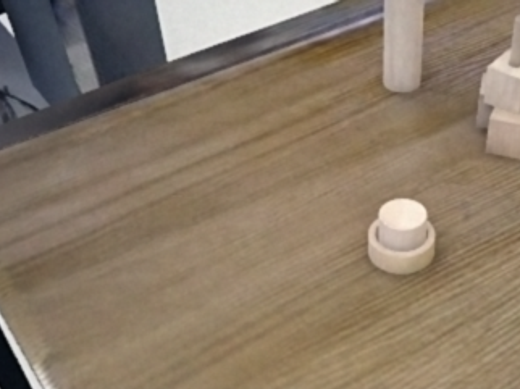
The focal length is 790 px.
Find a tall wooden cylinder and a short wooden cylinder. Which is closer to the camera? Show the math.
Tall wooden cylinder: pixel (399, 37), depth: about 59.3 cm
Short wooden cylinder: pixel (399, 217), depth: about 47.0 cm
Depths: 47.0 < 59.3
Closer to the camera: short wooden cylinder
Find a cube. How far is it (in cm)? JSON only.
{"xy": [512, 83], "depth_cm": 53.5}
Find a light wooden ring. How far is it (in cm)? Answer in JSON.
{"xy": [385, 257], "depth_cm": 47.2}
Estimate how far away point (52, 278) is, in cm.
48.1
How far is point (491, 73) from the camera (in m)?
0.541
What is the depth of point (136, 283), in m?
0.477
